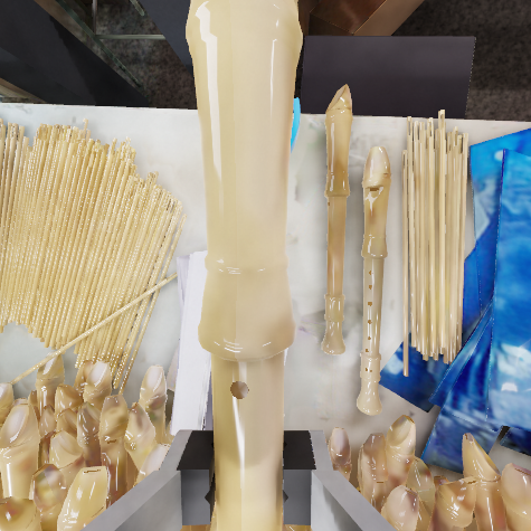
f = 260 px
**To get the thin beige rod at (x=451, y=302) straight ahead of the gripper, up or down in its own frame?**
down

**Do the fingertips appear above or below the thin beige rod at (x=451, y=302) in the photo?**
below

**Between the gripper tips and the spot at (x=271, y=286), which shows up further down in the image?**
the gripper tips

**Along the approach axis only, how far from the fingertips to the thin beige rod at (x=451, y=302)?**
0.222 m

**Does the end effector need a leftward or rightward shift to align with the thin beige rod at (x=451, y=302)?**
right

